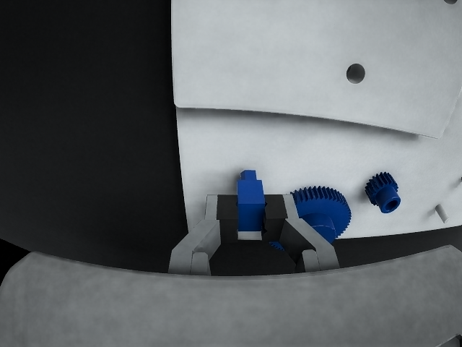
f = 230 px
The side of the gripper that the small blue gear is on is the right.
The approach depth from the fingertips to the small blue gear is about 0.4 inches.
